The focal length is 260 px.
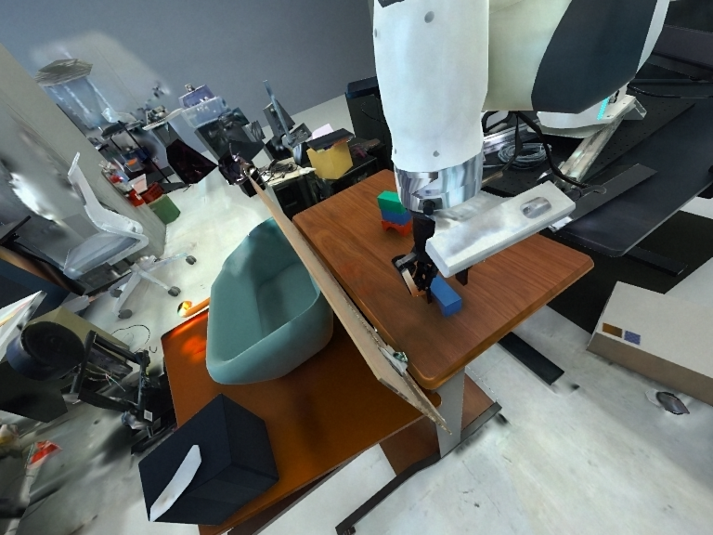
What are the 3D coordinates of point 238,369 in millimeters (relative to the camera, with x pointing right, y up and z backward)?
(-190, -163, -418)

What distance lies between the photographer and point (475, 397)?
3.064ft

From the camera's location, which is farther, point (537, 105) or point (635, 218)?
point (635, 218)

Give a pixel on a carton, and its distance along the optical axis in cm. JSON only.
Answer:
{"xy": [655, 334], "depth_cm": 86.1}

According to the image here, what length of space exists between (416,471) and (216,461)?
729 millimetres

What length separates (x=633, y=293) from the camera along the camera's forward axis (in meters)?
0.976

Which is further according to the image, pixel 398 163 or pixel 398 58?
pixel 398 163

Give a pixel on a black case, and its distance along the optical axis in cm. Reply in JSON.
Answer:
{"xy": [178, 471], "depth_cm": 33.5}

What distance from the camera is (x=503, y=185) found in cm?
66.6

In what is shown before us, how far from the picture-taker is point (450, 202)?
0.255m

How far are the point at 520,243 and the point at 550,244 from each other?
0.044 meters

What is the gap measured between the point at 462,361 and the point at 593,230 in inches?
15.91

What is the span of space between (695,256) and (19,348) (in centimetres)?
249.9

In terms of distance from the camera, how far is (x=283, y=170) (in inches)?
64.74

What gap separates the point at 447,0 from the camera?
6.34 inches

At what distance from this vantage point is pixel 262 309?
0.719 meters

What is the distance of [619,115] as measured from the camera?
2.214 ft

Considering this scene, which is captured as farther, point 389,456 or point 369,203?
point 389,456

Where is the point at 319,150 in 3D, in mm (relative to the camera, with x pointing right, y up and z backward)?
(-204, 654, -1452)
